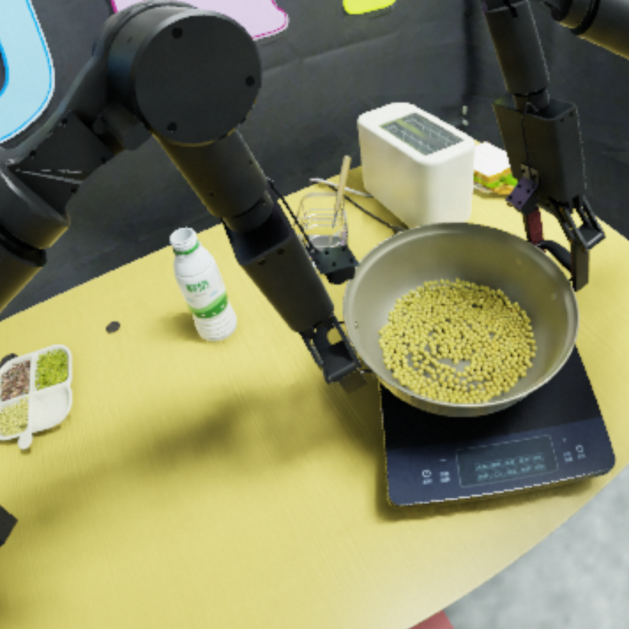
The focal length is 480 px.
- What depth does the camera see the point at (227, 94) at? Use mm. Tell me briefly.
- I'd say 186 millimetres.
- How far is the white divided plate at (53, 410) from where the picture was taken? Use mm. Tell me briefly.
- Approximately 662 millimetres.
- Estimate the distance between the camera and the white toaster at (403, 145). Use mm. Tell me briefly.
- Around 744 millimetres.
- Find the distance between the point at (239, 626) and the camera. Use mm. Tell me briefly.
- Close to 452 millimetres.
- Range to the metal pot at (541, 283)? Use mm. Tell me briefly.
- 557 millimetres from the camera.
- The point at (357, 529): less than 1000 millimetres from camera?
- yes
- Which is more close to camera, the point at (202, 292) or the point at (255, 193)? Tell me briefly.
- Closer: the point at (255, 193)
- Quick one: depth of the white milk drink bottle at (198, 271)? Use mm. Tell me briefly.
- About 625 millimetres.
